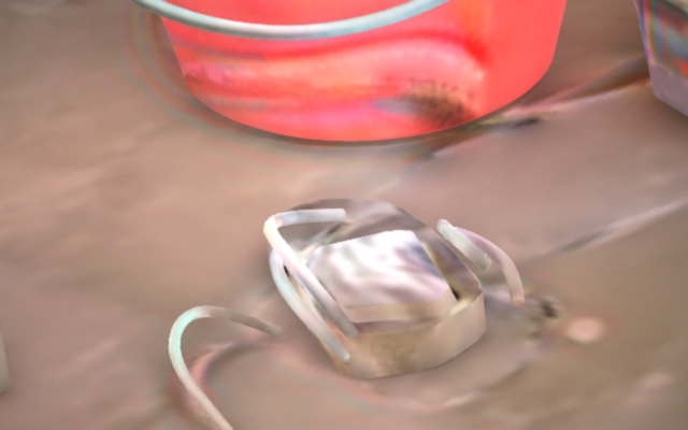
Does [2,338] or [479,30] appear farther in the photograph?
[479,30]

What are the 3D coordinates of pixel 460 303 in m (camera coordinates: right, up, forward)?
(0.029, -0.022, 0.648)

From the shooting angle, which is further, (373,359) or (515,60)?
(515,60)

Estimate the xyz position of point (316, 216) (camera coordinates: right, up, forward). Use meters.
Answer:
(-0.007, 0.000, 0.676)

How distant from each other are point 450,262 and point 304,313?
0.043 meters

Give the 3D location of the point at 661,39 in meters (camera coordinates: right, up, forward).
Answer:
(0.089, 0.049, 0.738)

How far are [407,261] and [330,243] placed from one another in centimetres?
3.4

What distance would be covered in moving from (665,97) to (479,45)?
0.059 meters

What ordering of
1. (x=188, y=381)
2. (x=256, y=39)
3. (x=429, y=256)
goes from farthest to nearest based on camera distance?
(x=256, y=39) > (x=429, y=256) > (x=188, y=381)

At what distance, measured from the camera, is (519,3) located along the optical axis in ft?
2.416

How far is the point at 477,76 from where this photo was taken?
2.439ft

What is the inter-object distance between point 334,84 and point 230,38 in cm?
3.2

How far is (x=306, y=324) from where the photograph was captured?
25.42 inches

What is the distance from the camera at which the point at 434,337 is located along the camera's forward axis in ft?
2.111

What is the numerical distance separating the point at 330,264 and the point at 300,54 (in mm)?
99

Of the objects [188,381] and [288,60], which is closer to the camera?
[188,381]

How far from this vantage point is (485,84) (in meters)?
0.747

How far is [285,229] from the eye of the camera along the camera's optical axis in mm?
687

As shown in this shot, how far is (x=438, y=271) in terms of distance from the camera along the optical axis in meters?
0.653

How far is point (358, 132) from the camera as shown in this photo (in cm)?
74.7

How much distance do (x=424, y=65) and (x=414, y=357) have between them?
11.7 centimetres

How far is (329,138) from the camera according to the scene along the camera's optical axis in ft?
2.461

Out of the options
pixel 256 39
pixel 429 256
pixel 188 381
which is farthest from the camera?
pixel 256 39
